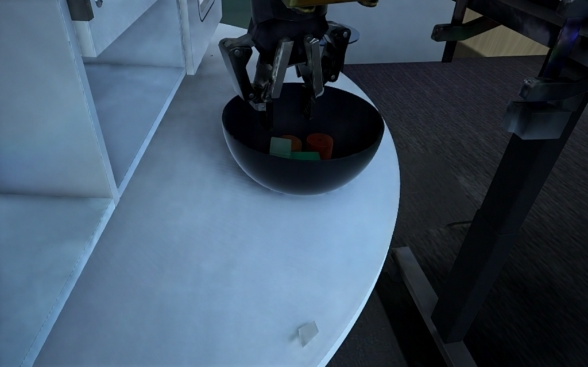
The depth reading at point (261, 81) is forty-two centimetres.
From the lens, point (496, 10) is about fifty-five centimetres away.
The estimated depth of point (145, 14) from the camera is forty-five centimetres.
